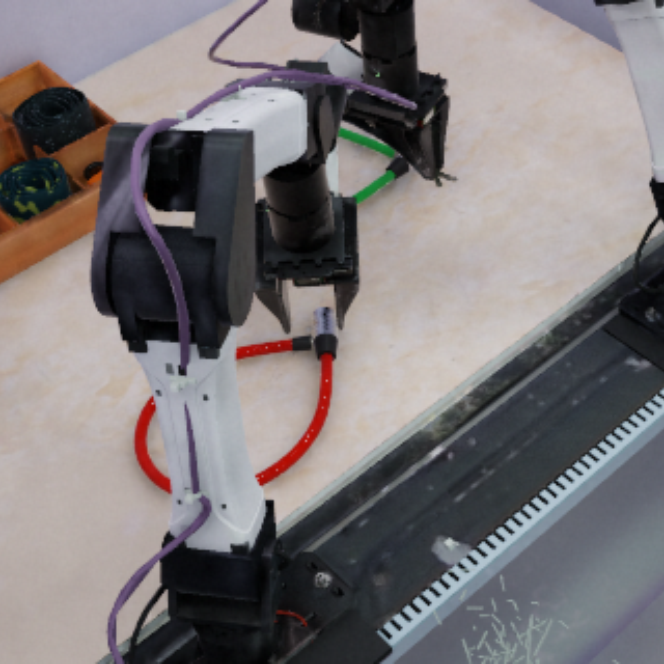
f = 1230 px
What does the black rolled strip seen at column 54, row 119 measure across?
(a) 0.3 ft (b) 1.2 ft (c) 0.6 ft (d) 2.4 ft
a
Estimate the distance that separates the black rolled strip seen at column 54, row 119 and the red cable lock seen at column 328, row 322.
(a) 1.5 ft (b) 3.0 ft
a
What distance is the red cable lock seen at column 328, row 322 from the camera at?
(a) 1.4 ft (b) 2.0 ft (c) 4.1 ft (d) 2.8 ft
c
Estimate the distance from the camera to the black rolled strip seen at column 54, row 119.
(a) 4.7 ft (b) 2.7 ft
a
